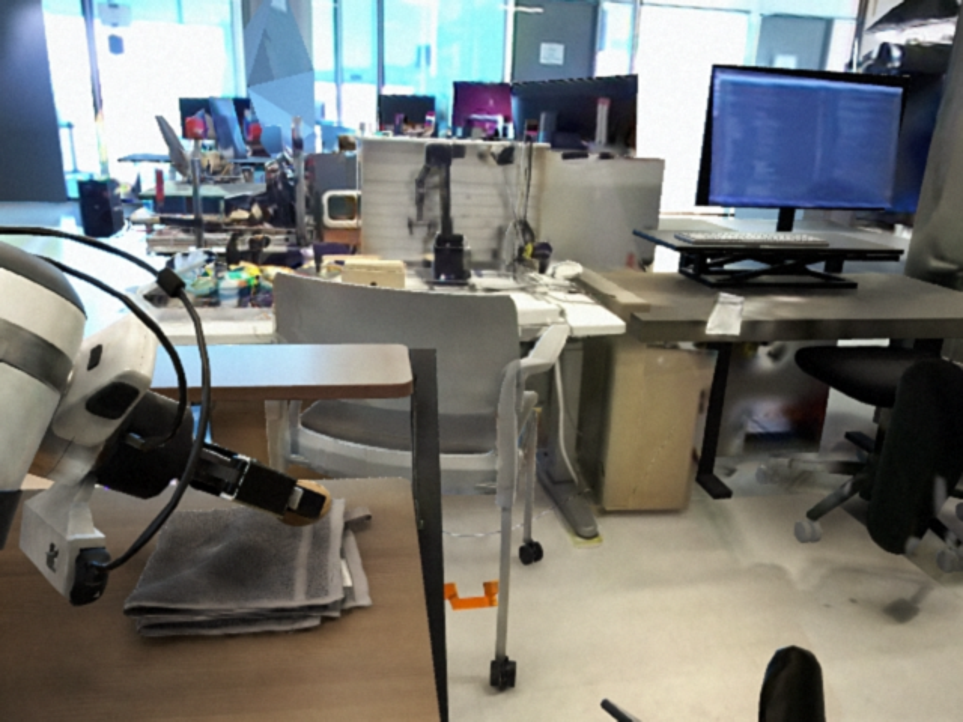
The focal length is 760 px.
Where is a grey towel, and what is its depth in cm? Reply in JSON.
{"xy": [214, 575], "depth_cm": 61.0}
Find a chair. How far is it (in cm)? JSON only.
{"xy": [494, 390], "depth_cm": 141.8}
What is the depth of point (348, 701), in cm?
52.4
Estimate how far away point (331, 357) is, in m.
0.840
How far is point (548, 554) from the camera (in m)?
2.028
